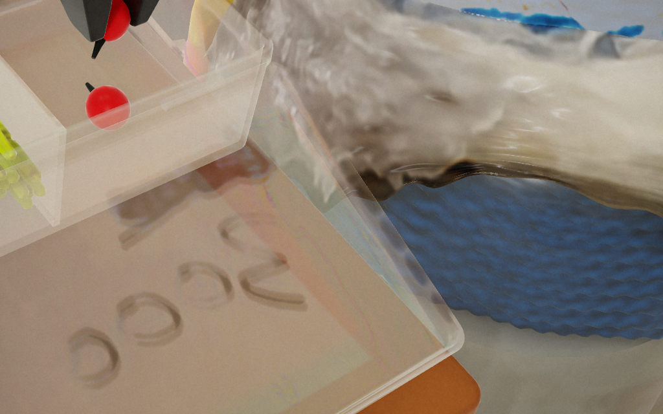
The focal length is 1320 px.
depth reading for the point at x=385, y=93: 41.4 cm
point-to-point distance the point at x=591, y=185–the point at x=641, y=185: 1.5 cm
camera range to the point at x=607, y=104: 40.0 cm
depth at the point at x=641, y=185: 40.3 cm
